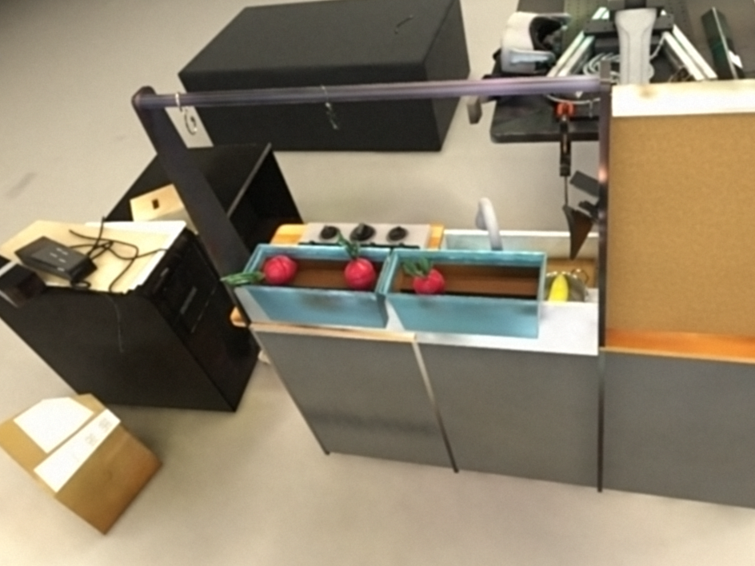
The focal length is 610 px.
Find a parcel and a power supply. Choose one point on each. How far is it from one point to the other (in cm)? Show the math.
Parcel: at (101, 464), depth ≈ 149.1 cm
Power supply: at (61, 262), depth ≈ 145.6 cm
Difference across the image ≈ 50.8 cm
Depth difference = 149.1 - 145.6 = 3.5 cm
Straight-line distance = √(difference across the image² + depth difference²) = √(50.8² + 3.5²) = 50.9 cm
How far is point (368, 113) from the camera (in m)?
2.442
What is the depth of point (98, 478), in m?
1.491
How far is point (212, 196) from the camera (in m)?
1.086
